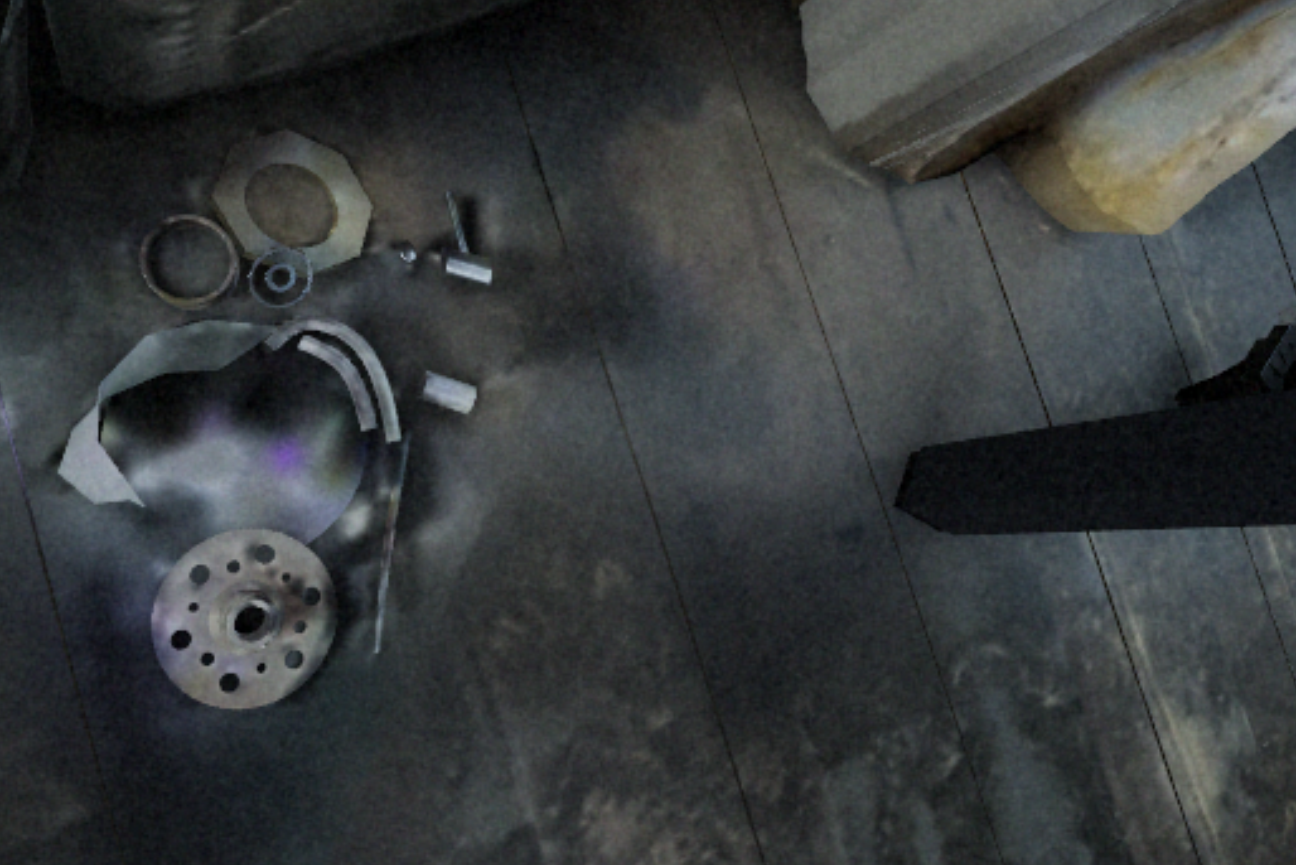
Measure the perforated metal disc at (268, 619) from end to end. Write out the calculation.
True size ≈ 10.1 cm
Endpoints: (151, 619), (337, 619)
Size in the image = 337 - 151 = 186 px
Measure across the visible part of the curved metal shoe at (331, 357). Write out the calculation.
True size ≈ 8.3 cm
Endpoints: (285, 320), (395, 410)
Size in the image = sqrt((395 - 285)^2 + (410 - 320)^2) = 142 px
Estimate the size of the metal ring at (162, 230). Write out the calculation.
True size ≈ 5.8 cm
Endpoints: (189, 214), (189, 309)
Size in the image = 309 - 214 = 95 px
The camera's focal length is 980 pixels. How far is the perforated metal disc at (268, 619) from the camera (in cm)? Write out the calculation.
Depth = focal length * true size / size in the image = 980 * 10.1 / 186 = 53.2 cm
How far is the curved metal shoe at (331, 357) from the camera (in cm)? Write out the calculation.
Depth = focal length * true size / size in the image = 980 * 8.3 / 142 = 57.3 cm
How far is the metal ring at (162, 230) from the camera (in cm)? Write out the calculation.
Depth = focal length * true size / size in the image = 980 * 5.8 / 95 = 59.8 cm
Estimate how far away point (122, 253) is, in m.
0.579
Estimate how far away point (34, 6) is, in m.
0.585
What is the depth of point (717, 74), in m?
0.760
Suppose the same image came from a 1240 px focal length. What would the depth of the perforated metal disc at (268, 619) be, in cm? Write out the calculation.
Depth = focal length * true size / size in the image = 1240 * 10.1 / 186 = 67.3 cm
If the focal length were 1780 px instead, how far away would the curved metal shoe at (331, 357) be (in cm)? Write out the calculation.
Depth = focal length * true size / size in the image = 1780 * 8.3 / 142 = 104.0 cm
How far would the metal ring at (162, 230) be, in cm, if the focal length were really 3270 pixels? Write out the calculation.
Depth = focal length * true size / size in the image = 3270 * 5.8 / 95 = 199.6 cm
